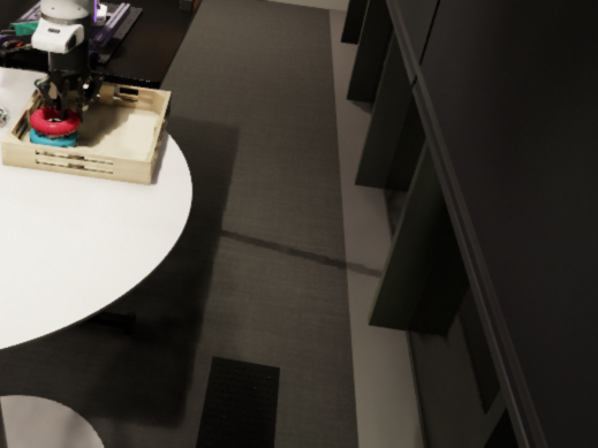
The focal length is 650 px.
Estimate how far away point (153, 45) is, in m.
1.854
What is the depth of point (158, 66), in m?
1.738
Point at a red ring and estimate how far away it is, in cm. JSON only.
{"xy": [63, 127], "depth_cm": 127.5}
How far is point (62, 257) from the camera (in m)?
1.065
